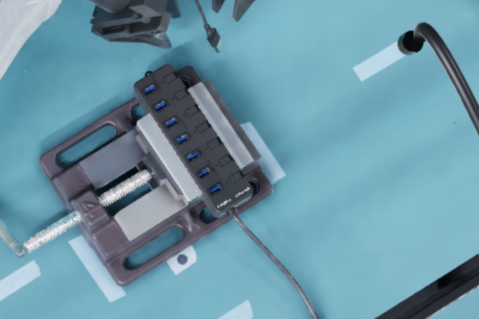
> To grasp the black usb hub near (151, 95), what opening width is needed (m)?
It's about 0.05 meters across.
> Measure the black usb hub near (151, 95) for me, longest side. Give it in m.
It comes to about 0.17 meters.
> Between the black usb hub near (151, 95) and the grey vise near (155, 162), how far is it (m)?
It's about 0.07 meters.
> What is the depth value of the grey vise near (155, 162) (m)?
The depth is 2.54 meters.
